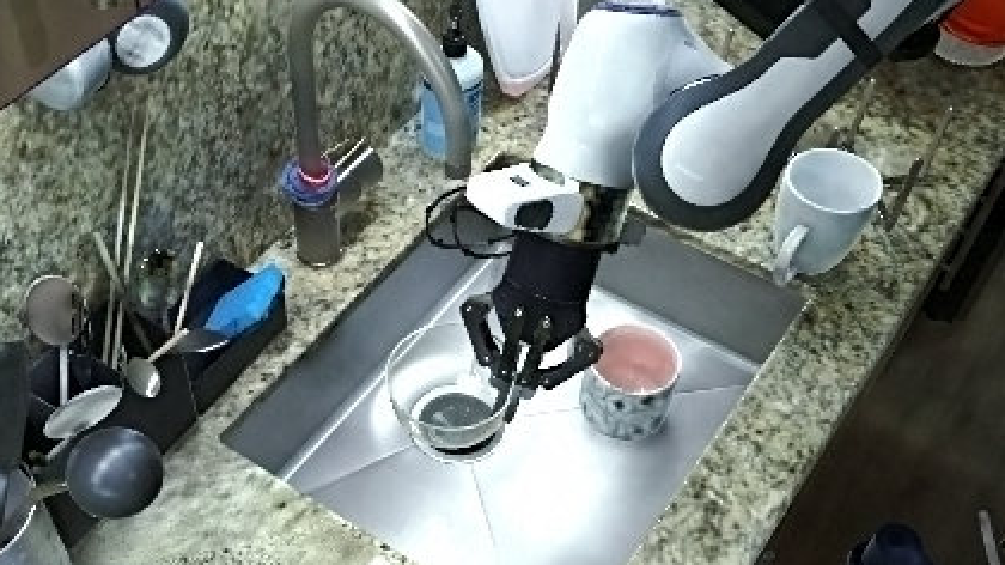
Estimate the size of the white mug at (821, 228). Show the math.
Real span ≈ 12.7 cm
Opposite edges: (810, 274), (841, 151)
Apparent span = √((841 − 810)² + (274 − 151)²) = 127 px
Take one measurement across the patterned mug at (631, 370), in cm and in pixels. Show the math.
Real span ≈ 13.0 cm
Opposite edges: (624, 440), (636, 323)
Apparent span = √((636 − 624)² + (440 − 323)²) = 118 px
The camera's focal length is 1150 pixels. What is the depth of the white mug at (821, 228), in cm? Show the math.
Distance = focal length × real span / apparent span = 1150 × 12.7 / 127 = 115.0 cm
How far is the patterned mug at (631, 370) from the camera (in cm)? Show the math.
Distance = focal length × real span / apparent span = 1150 × 13.0 / 118 = 126.7 cm
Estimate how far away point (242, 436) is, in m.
1.145
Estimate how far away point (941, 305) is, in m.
2.292
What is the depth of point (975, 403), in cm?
223.4
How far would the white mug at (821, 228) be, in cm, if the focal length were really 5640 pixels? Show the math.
Distance = focal length × real span / apparent span = 5640 × 12.7 / 127 = 564.0 cm
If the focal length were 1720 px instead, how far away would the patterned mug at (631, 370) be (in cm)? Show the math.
Distance = focal length × real span / apparent span = 1720 × 13.0 / 118 = 189.5 cm
